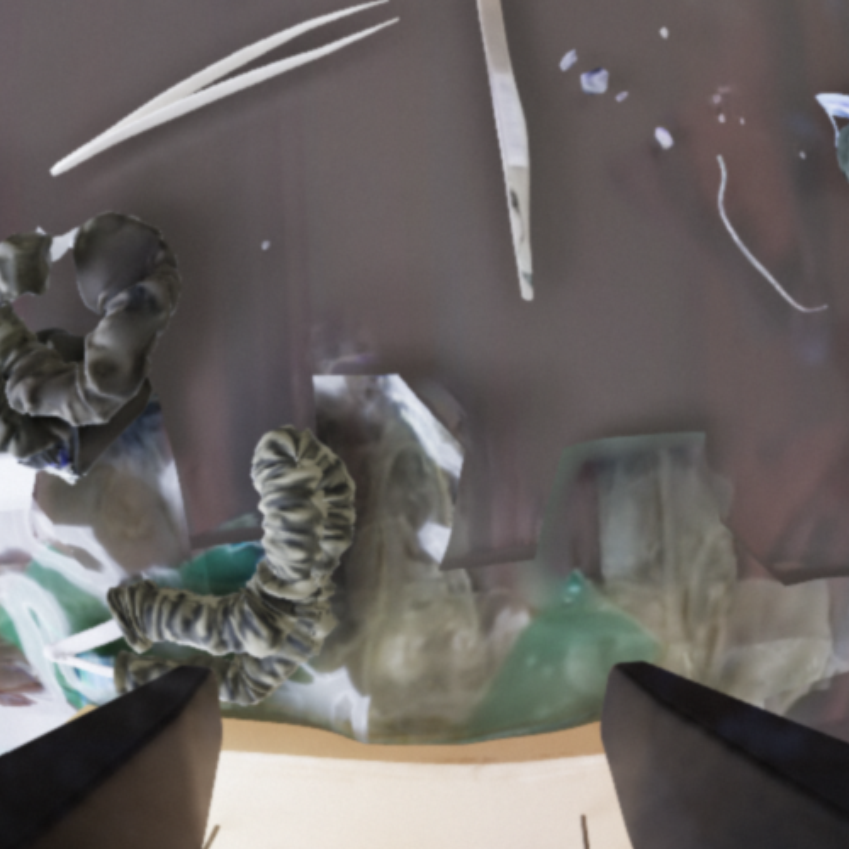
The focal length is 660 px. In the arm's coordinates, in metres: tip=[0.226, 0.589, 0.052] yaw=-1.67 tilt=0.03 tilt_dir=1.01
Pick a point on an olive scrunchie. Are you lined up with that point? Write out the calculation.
Olive scrunchie: at (291, 593)
Spot straight below the gripper: (401, 511)
Offset right in the image: about -0.027 m
Offset up in the image: about -0.017 m
Image right, in the arm's axes = (cos(yaw), sin(yaw)) = (cos(-1.67), sin(-1.67)) = (-0.099, -0.995)
Image up, in the arm's axes = (-sin(yaw), cos(yaw)) = (0.995, -0.099)
Move = offset right * image right + offset up * image up = -0.027 * (-0.099, -0.995) + (-0.017) * (0.995, -0.099) = (-0.014, 0.029) m
New position = tip + move = (0.226, 0.589) + (-0.014, 0.029) = (0.212, 0.618) m
Length of the move = sqrt((-0.014)^2 + 0.029^2) = 0.032 m
Lined up (within 0.02 m)? 0.032 >= 0.02, so no
